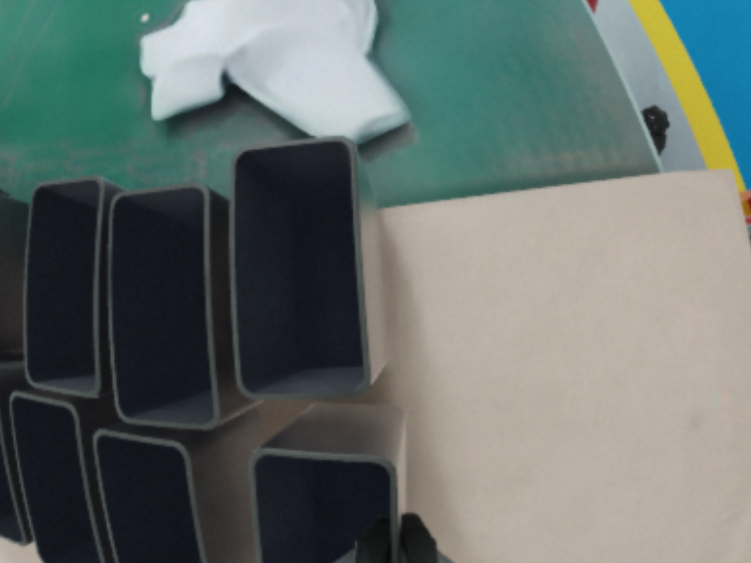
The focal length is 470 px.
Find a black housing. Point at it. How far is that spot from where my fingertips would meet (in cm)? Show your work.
Where the fingertips would meet: pixel (398, 541), depth ~ 8.8 cm
Black housing: pixel (317, 282), depth ~ 13.8 cm
Forward = object depth - fingertip depth = 13.8 - 8.8 = 5.0 cm
Right of the fingertips ~ -2.7 cm
Down from the fingertips ~ -5.4 cm
Straight-line distance = sqrt(forward**2 + right**2 + down**2) = sqrt(5.0**2 + (-2.7)**2 + (-5.4)**2) = 7.8 cm
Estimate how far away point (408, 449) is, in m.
0.13
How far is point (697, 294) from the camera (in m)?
0.14
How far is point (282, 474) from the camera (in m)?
0.09
